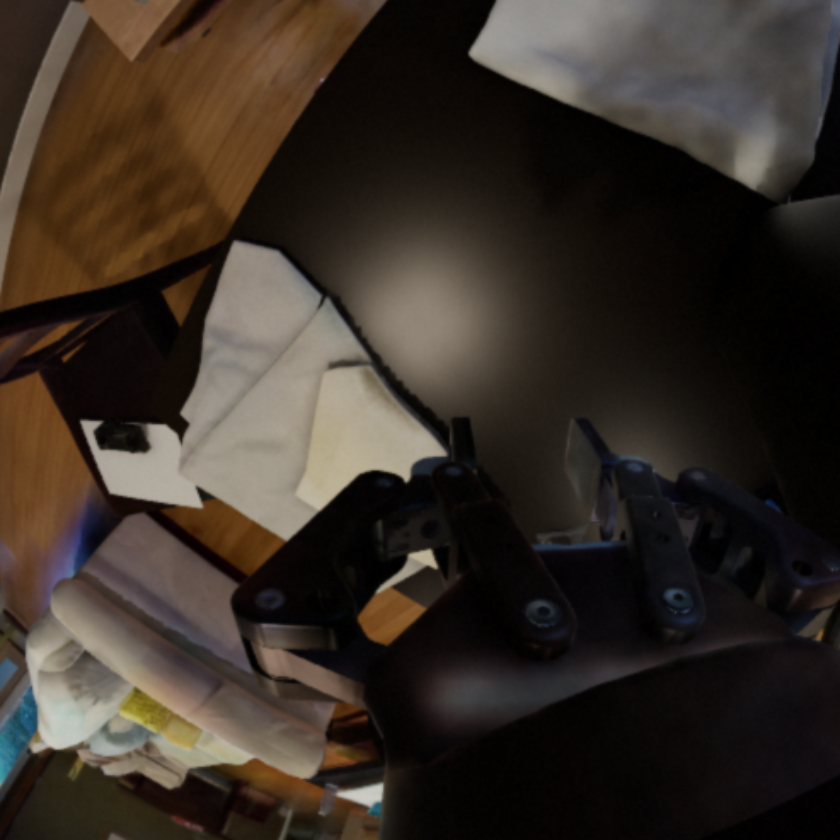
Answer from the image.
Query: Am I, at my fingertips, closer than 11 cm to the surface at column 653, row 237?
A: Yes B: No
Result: B: No
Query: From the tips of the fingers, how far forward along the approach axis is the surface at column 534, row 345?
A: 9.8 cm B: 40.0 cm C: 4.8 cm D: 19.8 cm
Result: D: 19.8 cm
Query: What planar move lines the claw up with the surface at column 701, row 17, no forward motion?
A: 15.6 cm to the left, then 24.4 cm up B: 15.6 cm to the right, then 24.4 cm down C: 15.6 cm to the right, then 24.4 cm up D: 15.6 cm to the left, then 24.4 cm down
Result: C: 15.6 cm to the right, then 24.4 cm up
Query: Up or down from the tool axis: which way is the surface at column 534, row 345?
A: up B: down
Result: B: down
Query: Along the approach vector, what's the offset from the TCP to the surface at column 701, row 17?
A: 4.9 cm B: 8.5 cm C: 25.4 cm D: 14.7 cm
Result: D: 14.7 cm
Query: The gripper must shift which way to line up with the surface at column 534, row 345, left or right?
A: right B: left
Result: A: right
